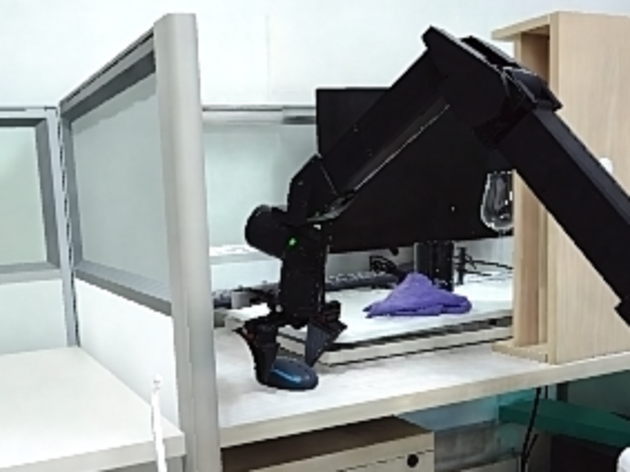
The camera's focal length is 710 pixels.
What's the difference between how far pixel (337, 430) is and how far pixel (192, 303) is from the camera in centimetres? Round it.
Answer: ~37 centimetres.
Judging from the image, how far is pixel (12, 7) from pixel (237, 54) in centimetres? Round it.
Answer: ~44 centimetres.
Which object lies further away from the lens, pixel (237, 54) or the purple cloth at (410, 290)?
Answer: Pixel (237, 54).
